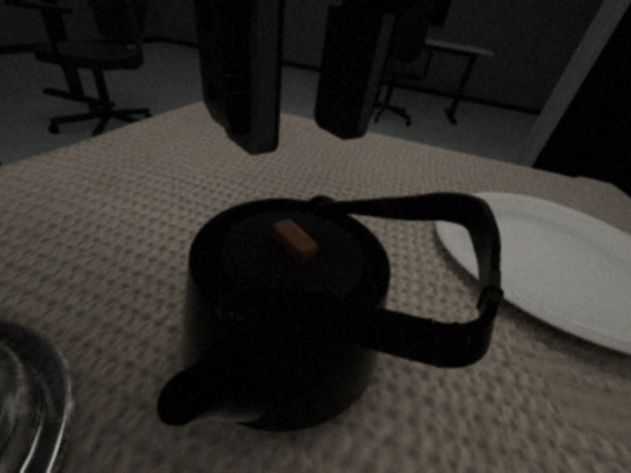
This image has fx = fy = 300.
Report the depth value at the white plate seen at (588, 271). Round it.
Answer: ~0.23 m
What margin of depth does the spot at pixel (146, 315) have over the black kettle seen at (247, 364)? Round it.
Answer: ~0.05 m
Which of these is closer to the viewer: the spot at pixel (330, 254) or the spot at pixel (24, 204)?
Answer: the spot at pixel (330, 254)
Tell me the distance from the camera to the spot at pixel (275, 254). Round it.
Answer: ~0.12 m
